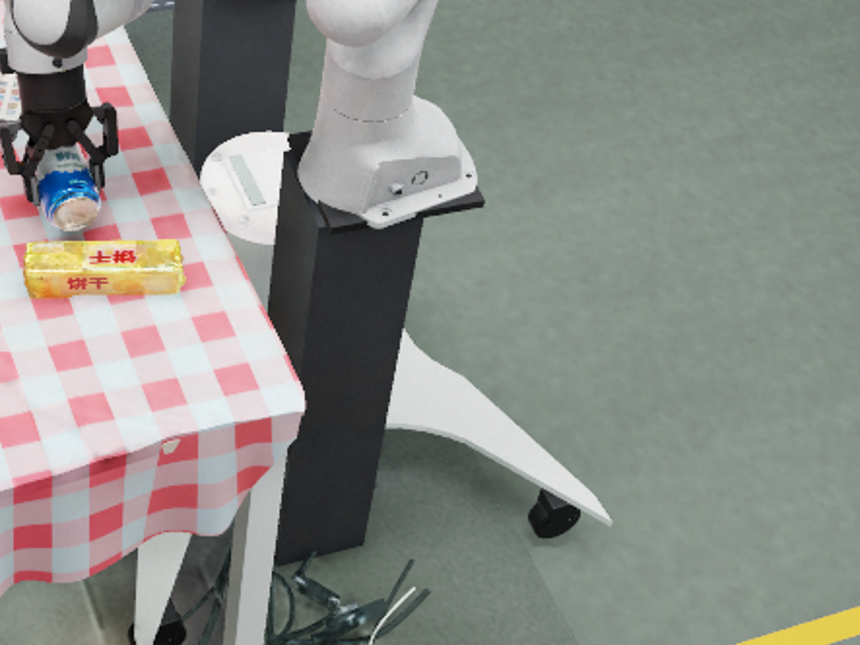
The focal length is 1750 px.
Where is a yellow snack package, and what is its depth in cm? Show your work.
Location: (51, 272)
Opposite edges: (23, 270), (184, 267)
Size in the image = sqrt((184 - 23)**2 + (270 - 267)**2) = 161 px
Actual size ~ 17.7 cm
Depth = focal length * actual size / size in the image = 1750 * 17.7 / 161 = 192.4 cm
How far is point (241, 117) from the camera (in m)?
2.651
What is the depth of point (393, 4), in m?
1.873
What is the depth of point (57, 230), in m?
2.052
